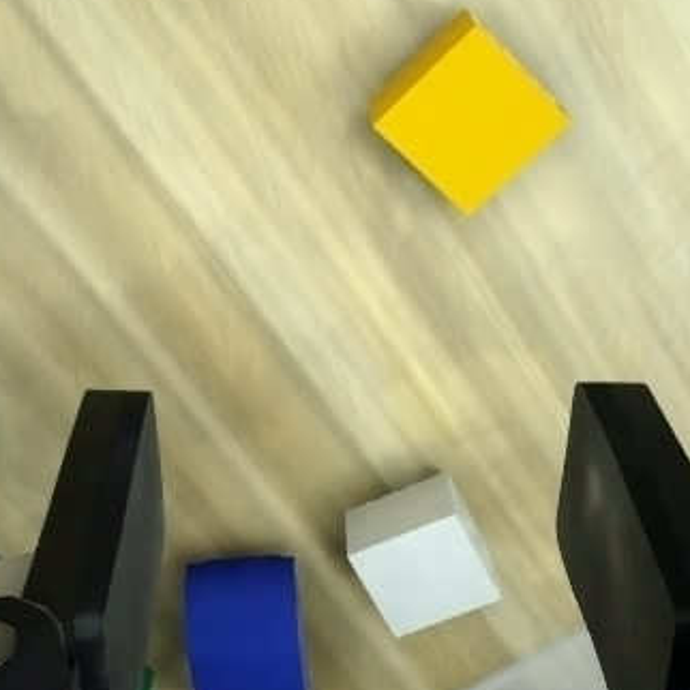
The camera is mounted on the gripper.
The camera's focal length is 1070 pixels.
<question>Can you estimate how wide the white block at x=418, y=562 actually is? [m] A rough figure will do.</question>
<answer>The white block at x=418, y=562: about 0.04 meters.</answer>
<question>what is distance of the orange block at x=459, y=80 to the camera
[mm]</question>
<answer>Depth: 237 millimeters.</answer>
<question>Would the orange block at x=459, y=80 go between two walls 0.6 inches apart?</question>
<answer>No.</answer>
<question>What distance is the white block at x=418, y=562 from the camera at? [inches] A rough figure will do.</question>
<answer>It's about 11 inches away.</answer>
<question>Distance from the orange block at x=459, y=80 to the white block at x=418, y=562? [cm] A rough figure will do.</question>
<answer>Estimated: 13 centimeters.</answer>
